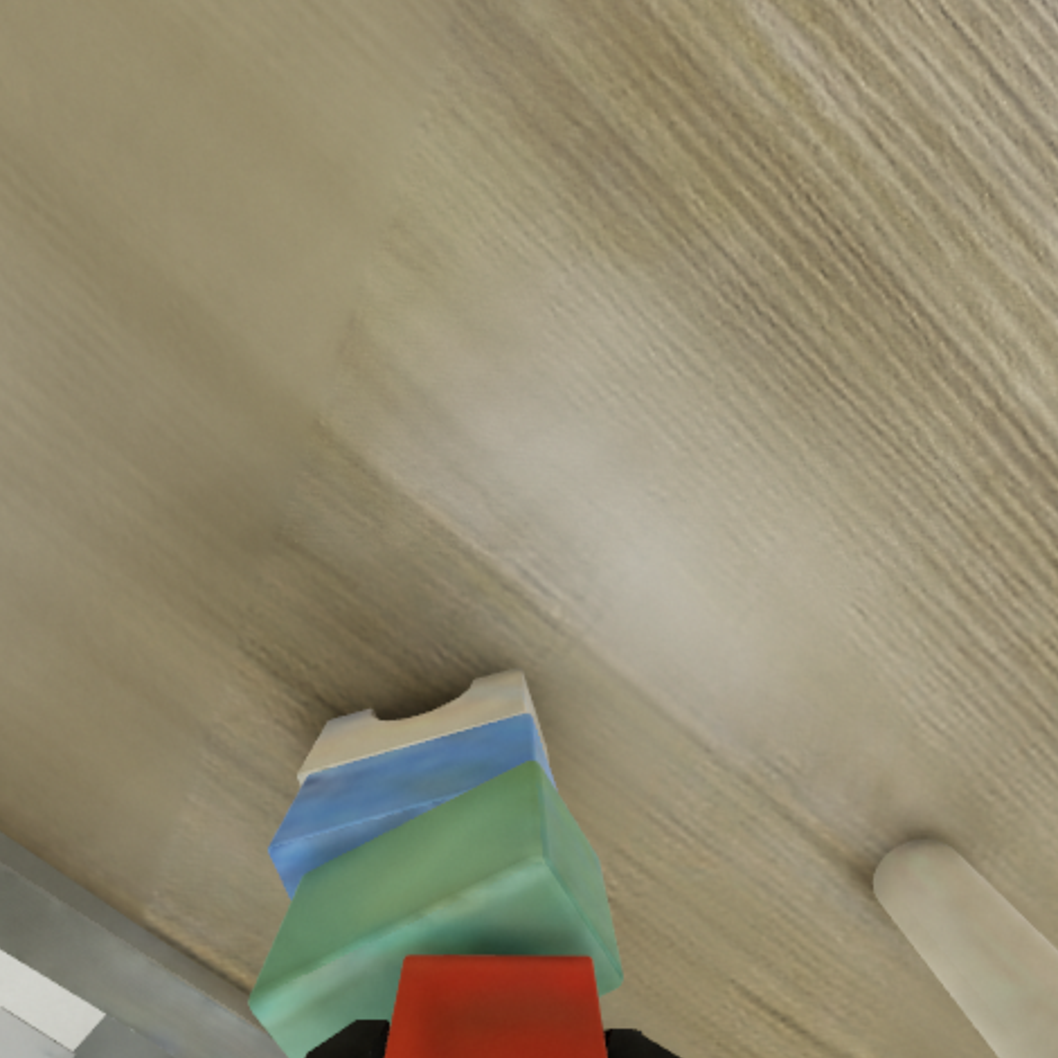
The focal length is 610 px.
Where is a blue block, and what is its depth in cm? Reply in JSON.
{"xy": [431, 766], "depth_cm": 14.1}
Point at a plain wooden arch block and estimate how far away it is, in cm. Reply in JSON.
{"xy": [368, 739], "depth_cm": 16.4}
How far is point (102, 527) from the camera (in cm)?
17.2
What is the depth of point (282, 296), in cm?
15.8
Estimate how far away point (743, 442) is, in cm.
16.7
